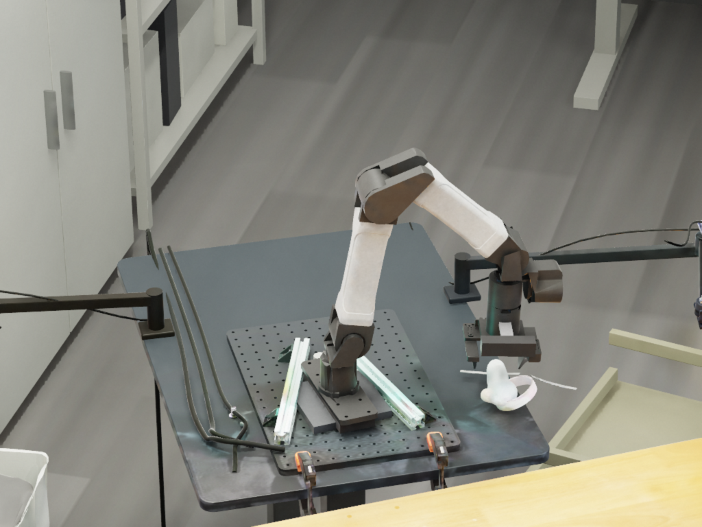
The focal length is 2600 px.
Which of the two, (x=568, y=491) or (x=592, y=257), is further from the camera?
(x=592, y=257)

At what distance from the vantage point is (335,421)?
435.1 cm

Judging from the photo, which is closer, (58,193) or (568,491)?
(568,491)

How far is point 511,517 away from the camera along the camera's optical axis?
4.154 m

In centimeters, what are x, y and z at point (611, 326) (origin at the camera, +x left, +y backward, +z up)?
(-61.0, -608.9, -14.9)

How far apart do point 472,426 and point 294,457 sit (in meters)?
0.319

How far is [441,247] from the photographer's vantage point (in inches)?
253.08

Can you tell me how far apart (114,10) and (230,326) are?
1.561m

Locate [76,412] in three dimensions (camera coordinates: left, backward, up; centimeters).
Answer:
(61.2, -579.0, -33.2)

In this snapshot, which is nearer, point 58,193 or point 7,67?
point 7,67

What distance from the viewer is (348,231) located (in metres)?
4.979

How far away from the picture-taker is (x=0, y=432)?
563.0 centimetres

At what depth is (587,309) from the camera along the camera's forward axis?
6.161 meters

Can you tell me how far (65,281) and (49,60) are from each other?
1.824ft

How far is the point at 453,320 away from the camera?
15.387 ft

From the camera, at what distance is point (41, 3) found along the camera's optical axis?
5.561 metres

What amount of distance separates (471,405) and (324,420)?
26.7 centimetres
